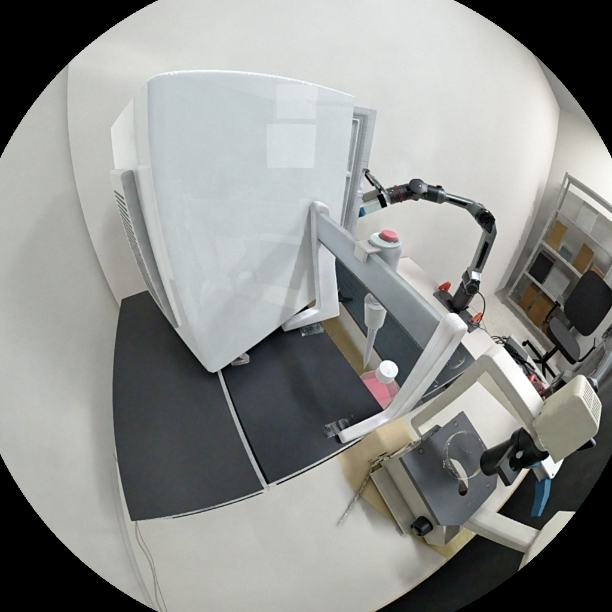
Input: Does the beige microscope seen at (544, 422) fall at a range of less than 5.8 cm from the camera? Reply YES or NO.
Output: NO
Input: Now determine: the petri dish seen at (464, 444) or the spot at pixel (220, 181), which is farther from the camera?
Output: The petri dish seen at (464, 444)
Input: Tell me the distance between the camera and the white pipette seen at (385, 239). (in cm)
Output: 26.3 cm
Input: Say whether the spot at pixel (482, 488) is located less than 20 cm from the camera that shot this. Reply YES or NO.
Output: NO
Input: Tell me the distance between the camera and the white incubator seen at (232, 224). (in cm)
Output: 26.0 cm
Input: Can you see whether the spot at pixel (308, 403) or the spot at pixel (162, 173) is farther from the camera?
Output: The spot at pixel (308, 403)
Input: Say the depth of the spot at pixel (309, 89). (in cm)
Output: 21.7 cm
